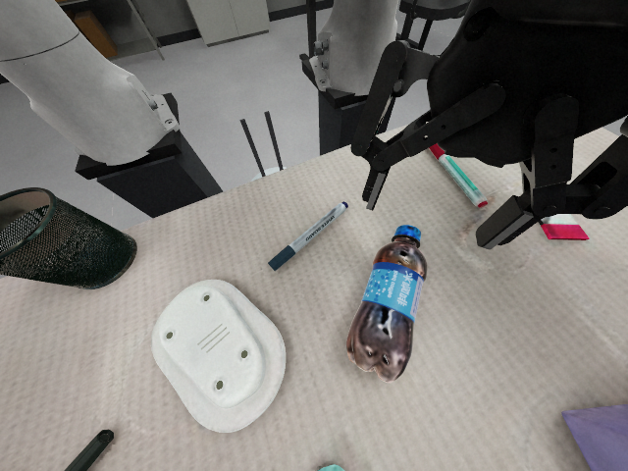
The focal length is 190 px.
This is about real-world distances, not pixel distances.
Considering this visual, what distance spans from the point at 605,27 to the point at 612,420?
0.272 meters

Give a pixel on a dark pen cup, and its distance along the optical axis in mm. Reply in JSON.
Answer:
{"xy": [110, 266], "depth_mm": 234}

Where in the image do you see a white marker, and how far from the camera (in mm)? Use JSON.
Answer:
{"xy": [327, 220], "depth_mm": 259}

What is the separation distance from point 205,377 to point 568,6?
29.2 cm

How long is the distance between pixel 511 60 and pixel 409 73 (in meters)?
0.042

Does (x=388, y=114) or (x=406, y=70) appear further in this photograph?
(x=388, y=114)

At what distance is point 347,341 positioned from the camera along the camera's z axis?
17.6cm

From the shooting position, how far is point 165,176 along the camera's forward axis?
1.248 feet

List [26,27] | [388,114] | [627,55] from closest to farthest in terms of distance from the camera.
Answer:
[627,55] < [26,27] < [388,114]

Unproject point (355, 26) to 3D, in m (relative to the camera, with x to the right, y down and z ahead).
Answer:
(0.073, -0.365, 0.324)

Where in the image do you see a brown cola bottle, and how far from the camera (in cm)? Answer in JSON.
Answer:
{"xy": [393, 281], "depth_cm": 17.8}

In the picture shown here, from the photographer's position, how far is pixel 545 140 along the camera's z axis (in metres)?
0.088

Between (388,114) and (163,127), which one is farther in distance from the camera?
(388,114)

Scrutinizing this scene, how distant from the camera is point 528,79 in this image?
0.082 meters

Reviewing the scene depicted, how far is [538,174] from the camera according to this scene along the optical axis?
9.7 cm

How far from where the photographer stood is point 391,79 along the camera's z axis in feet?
0.330

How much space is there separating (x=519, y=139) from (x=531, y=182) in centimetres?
2.8

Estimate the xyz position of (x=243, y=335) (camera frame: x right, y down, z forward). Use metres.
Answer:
(-0.070, 0.100, 0.186)

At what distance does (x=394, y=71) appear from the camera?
9.8cm

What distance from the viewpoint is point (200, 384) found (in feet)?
0.554
